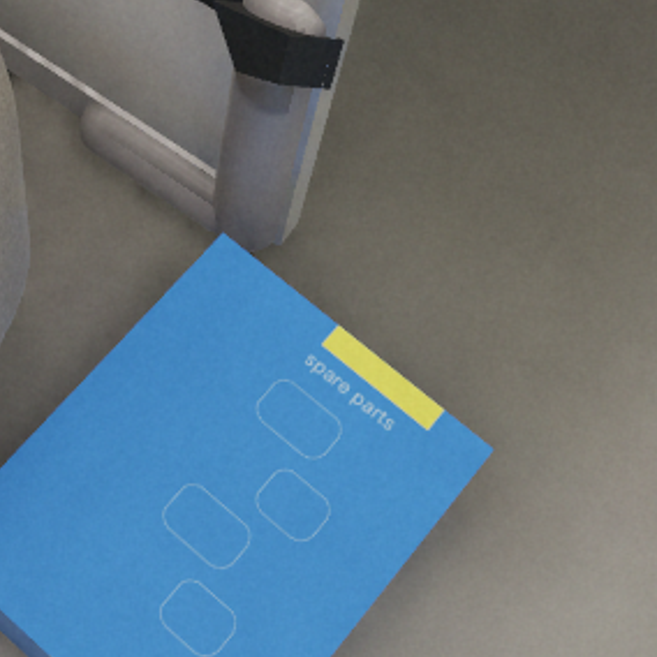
The nearer to the camera, of the spot at x=114, y=35 and the spot at x=486, y=128, is the spot at x=114, y=35.
The distance between the lens and the blue carton at x=264, y=424 is seven hundred twenty-eight millimetres.
From the lens, the spot at x=523, y=586 is about eight hundred seven millimetres away.
The distance from the camera to the spot at x=424, y=611 is seven hundred ninety-five millimetres.
The Euclidean distance from the spot at x=523, y=586 to the blue carton at x=264, y=424 measures one hundred seventy-five millimetres.
distance from the spot at x=486, y=128 to the spot at x=197, y=288 is roughly two hundred forty-two millimetres
